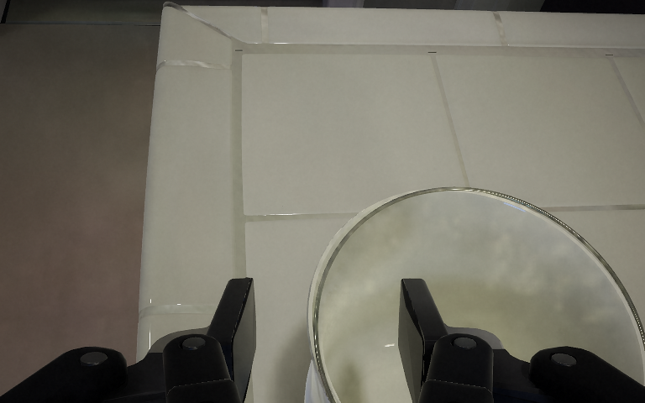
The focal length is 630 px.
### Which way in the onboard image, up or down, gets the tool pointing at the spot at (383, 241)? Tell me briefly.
Head up to aim at the spot at (383, 241).

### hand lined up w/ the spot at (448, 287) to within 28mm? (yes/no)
no

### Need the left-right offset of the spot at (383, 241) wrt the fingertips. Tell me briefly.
Just about 18mm to the right.

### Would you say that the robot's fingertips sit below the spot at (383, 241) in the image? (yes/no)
Yes.

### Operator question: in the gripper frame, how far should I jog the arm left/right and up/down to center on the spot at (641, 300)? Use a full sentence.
It's 146mm to the right and 44mm down in the gripper's frame.

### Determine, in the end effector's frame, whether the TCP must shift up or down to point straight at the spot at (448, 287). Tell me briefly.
The gripper should go down.

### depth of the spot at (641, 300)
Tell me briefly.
I'd estimate 292mm.

